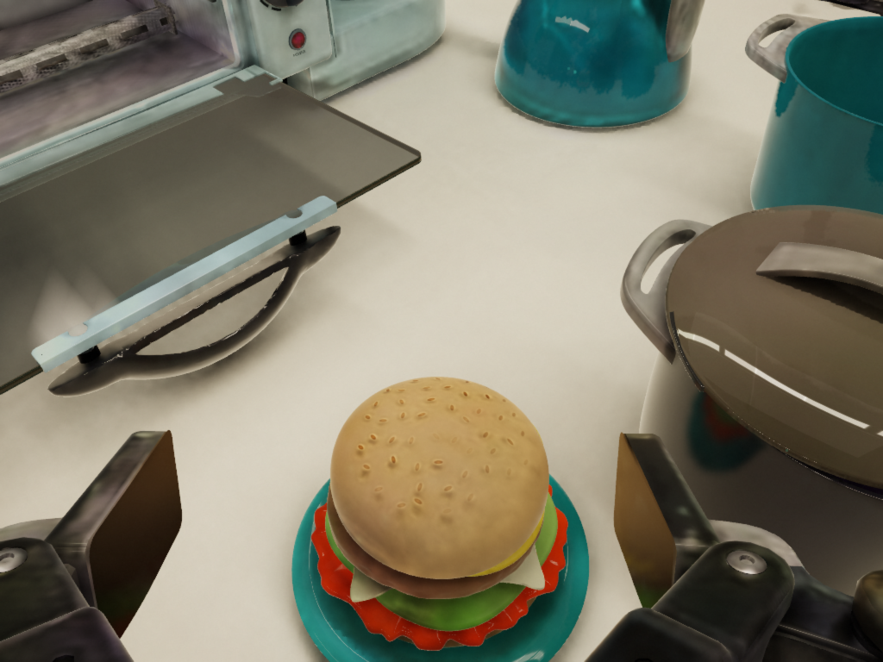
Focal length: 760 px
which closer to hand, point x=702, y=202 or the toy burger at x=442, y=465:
the toy burger at x=442, y=465
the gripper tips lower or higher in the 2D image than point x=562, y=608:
higher
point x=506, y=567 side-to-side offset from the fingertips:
right by 2.8 centimetres
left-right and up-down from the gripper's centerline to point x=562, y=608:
right by 4.7 centimetres, then down by 8.8 centimetres
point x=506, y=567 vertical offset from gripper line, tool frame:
down by 6.2 centimetres
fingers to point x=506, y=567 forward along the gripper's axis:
4.0 centimetres
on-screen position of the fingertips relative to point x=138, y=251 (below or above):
below
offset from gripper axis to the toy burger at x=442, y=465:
right by 0.9 centimetres, then down by 3.0 centimetres
